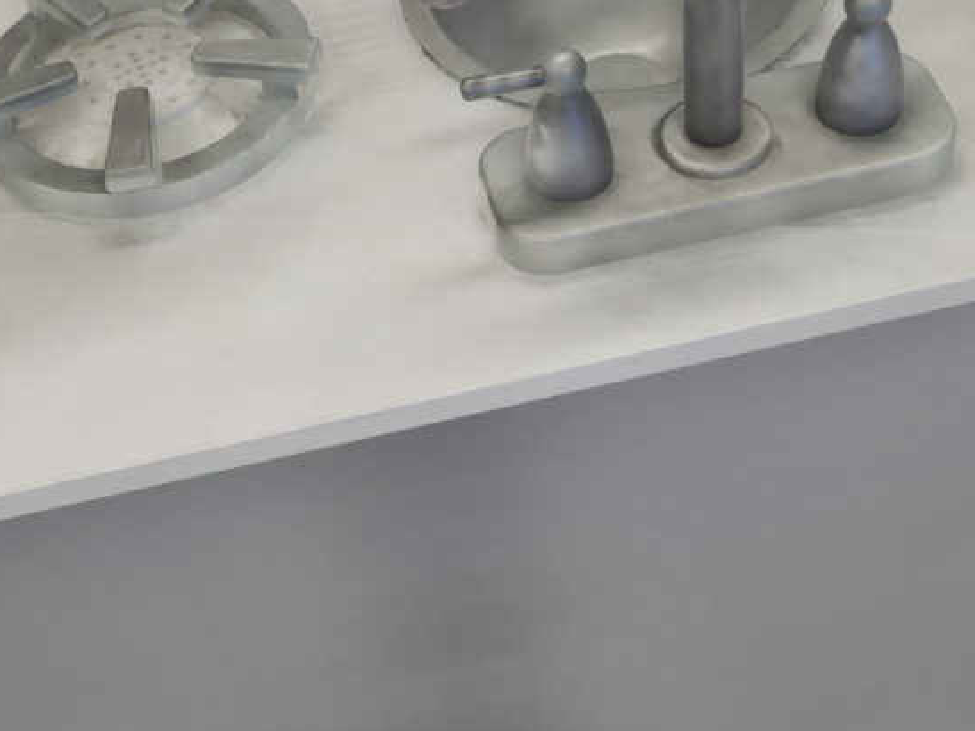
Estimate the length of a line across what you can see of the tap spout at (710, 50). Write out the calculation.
True size ≈ 1.9 cm
Edge pixels: (683, 50), (745, 50)
Apparent size = 745 - 683 = 62 px
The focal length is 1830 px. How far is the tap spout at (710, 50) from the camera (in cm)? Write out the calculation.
Distance = focal length * true size / apparent size = 1830 * 1.9 / 62 = 56.1 cm
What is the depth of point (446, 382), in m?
0.58
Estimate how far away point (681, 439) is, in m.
0.63
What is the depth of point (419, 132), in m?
0.66
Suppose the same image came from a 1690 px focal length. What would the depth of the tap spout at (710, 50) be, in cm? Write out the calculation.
Distance = focal length * true size / apparent size = 1690 * 1.9 / 62 = 51.8 cm
